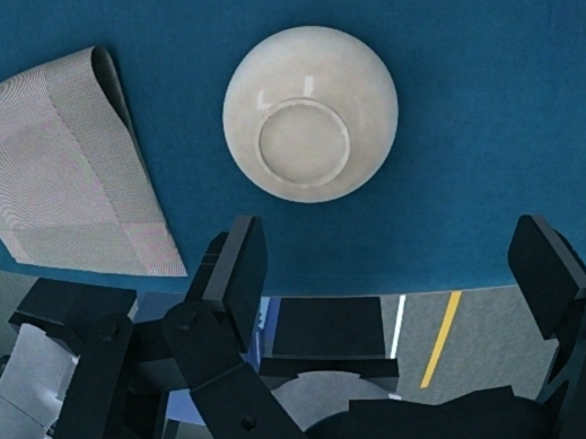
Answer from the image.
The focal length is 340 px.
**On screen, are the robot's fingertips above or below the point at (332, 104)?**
In the shot, the robot's fingertips are below the point at (332, 104).

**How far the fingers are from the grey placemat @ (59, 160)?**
Right now, the grey placemat @ (59, 160) is 30 cm from the gripper tips.

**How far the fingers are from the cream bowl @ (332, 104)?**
Right now, the cream bowl @ (332, 104) is 8 cm from the gripper tips.

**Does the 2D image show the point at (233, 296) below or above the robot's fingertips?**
The point at (233, 296) appears below the robot's fingertips in the 2D image.

